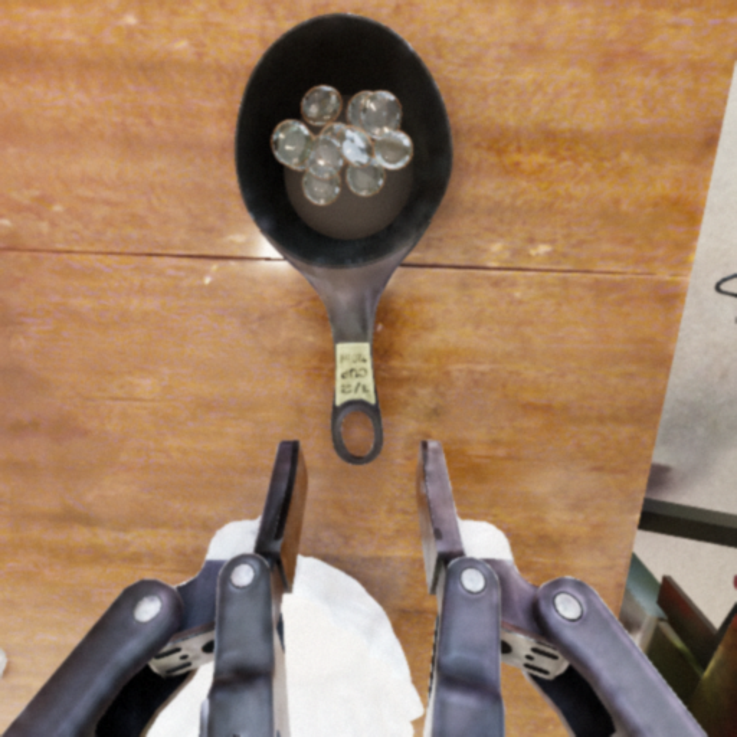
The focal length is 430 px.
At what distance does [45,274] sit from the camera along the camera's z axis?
212 millimetres

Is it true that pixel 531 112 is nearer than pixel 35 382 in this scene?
Yes

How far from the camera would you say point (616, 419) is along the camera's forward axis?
0.223 m

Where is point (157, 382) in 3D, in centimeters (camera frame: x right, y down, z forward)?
(-11.0, 0.7, 22.4)

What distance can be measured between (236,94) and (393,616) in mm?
287

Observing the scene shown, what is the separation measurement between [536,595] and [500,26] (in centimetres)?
21.4

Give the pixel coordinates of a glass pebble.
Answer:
[326, 167]

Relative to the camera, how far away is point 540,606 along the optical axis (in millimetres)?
89

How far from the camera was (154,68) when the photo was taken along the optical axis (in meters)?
0.189

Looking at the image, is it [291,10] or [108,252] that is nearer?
[291,10]

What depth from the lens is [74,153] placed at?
19.8cm

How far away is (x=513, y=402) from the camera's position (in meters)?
0.222

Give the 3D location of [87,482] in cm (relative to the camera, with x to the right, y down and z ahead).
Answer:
(-15.7, 6.4, 24.0)

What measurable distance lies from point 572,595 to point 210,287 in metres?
0.192

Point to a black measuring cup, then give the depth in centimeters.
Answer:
[347, 56], 16.6 centimeters

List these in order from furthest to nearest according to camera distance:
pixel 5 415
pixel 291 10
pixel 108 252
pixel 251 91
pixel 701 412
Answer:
pixel 701 412, pixel 5 415, pixel 108 252, pixel 291 10, pixel 251 91

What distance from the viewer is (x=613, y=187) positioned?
196 millimetres

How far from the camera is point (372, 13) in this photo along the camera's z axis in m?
0.182

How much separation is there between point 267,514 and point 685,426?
47.47 inches
